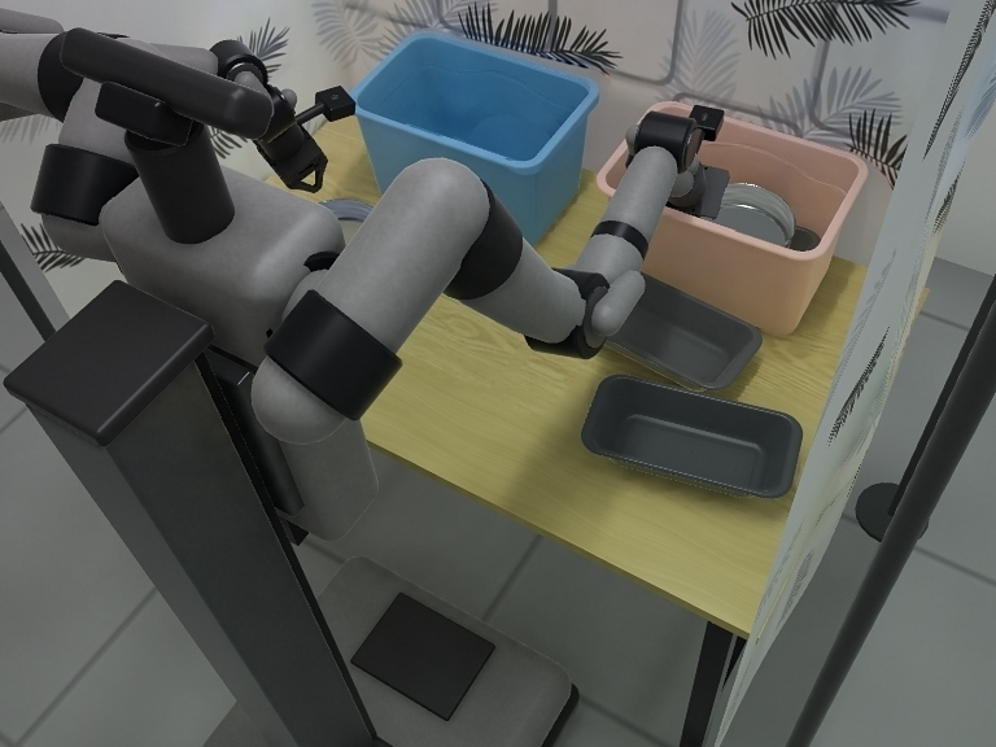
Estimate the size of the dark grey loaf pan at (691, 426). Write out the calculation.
Physical span ≈ 25.7 cm
Edge pixels: (587, 411), (797, 463)
Span in the image = √((797 - 587)² + (463 - 411)²) = 216 px
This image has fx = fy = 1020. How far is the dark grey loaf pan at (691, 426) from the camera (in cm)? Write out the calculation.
Depth = focal length · physical span / span in the image = 1020 · 25.7 / 216 = 121.4 cm
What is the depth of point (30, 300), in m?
1.41
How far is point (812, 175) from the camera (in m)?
1.39
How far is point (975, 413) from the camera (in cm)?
58.8
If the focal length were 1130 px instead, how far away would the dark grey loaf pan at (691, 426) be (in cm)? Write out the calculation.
Depth = focal length · physical span / span in the image = 1130 · 25.7 / 216 = 134.4 cm
